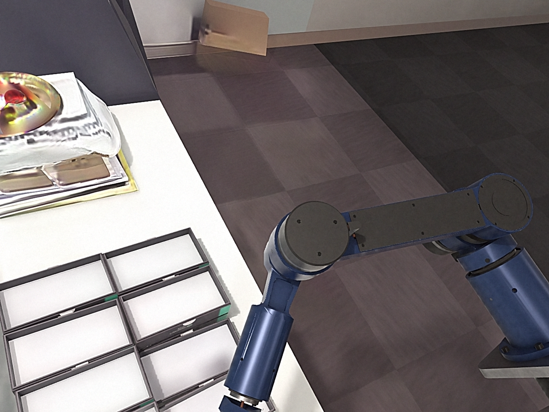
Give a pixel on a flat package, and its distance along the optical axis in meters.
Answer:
(79, 170), 1.034 meters

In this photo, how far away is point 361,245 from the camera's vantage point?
1.703 feet

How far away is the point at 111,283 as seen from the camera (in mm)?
858

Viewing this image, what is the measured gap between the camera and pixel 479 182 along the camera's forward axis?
0.581 metres

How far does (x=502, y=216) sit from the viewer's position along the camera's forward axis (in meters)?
0.569

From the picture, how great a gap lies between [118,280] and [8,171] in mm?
354

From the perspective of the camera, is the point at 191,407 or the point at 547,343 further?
the point at 191,407

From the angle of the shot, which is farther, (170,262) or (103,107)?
(103,107)

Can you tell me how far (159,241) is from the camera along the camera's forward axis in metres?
0.969

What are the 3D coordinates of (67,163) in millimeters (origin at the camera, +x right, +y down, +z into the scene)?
(-501, -103, 1035)

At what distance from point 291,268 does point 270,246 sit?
0.046 m

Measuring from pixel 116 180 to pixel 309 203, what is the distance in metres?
0.765

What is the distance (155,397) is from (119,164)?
1.971 feet

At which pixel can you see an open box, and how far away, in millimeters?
[94, 326], 824 millimeters

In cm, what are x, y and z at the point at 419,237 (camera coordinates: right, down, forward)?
(18.2, 4.0, 53.6)

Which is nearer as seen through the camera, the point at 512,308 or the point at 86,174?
the point at 512,308

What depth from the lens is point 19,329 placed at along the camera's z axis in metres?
0.771

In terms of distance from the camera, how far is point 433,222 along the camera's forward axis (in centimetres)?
54.6

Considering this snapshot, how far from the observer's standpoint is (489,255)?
0.614m
